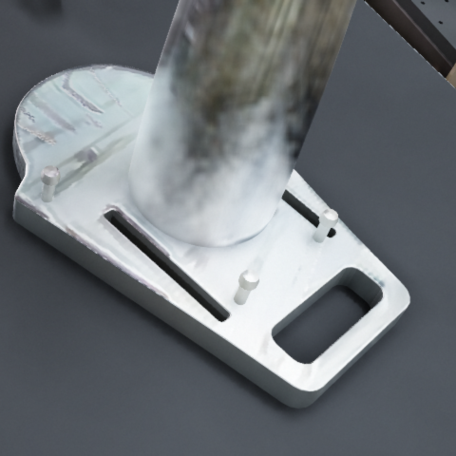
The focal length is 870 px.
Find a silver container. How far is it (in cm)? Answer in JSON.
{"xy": [189, 149], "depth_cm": 47.3}
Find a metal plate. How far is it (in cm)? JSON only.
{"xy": [66, 185], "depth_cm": 53.4}
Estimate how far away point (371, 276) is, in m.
0.543
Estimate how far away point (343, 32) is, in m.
0.438
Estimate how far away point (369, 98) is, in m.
0.700
